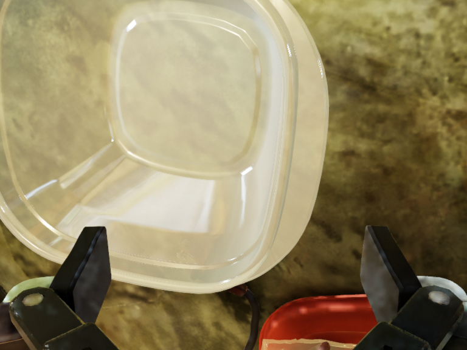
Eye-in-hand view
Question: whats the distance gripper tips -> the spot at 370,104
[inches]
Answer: 5.4 inches.

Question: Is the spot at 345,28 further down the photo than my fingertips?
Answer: No.

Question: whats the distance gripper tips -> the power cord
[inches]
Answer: 6.7 inches.

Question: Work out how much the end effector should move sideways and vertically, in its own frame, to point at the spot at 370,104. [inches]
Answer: Right 2.9 inches and up 0.7 inches.

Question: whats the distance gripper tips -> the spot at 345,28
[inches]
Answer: 5.6 inches.

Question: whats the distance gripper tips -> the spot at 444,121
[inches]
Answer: 6.0 inches.

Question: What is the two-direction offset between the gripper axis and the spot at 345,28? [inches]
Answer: Right 2.3 inches and up 2.2 inches.

